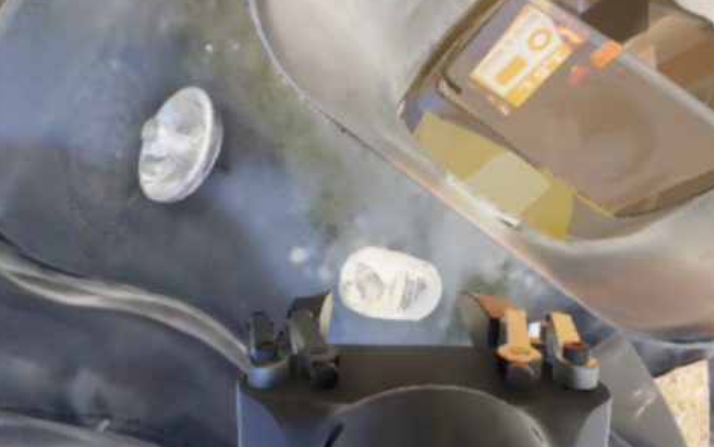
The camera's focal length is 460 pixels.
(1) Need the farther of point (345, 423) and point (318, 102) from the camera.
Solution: Point (318, 102)
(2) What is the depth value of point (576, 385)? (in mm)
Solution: Around 111 millimetres
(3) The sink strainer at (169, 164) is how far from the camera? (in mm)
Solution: Around 234 millimetres
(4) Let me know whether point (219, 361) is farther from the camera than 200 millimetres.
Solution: Yes
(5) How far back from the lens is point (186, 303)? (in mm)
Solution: Around 265 millimetres
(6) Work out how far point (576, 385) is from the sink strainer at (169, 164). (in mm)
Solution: Around 204 millimetres
